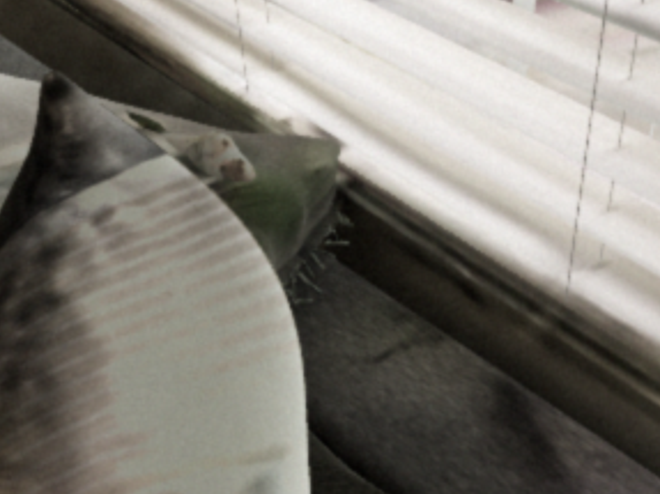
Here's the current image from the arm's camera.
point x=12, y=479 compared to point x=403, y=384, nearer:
Point x=12, y=479
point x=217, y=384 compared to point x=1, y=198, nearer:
Point x=217, y=384
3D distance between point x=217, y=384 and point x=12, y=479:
65 millimetres
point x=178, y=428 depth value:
309 millimetres
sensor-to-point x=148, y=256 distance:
307 millimetres
